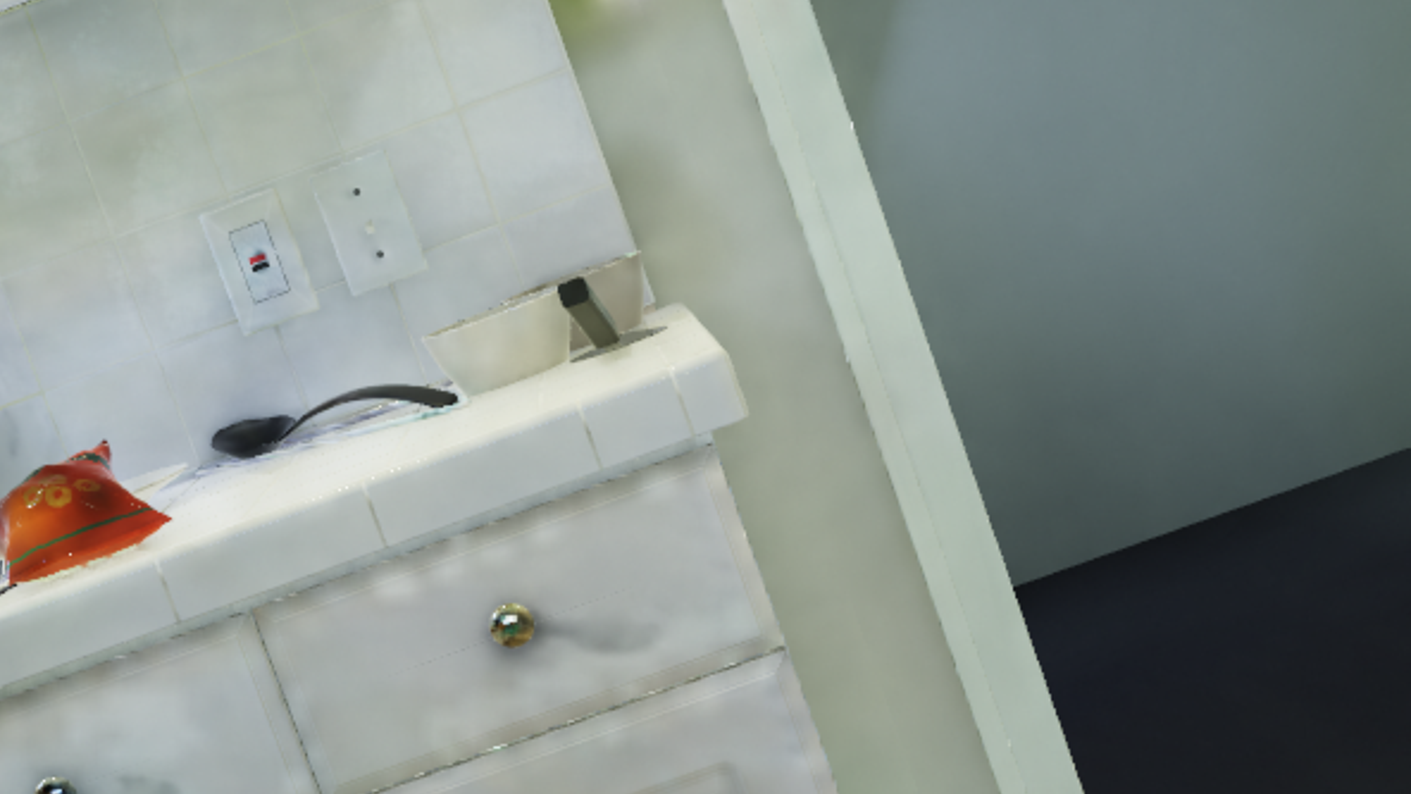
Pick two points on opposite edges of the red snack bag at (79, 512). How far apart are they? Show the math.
Actual size ≈ 10.2 cm
Endpoints: (7, 567), (119, 483)
Size in pixels = √((119 - 7)² + (567 - 483)²) = 140 px
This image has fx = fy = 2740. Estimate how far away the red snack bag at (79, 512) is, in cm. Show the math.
Depth = focal length × actual size / size in pixels = 2740 × 10.2 / 140 = 199.6 cm
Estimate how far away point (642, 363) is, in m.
1.989
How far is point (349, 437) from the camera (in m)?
2.291
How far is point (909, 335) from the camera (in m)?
2.471
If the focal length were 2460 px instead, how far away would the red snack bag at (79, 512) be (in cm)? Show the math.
Depth = focal length × actual size / size in pixels = 2460 × 10.2 / 140 = 179.2 cm
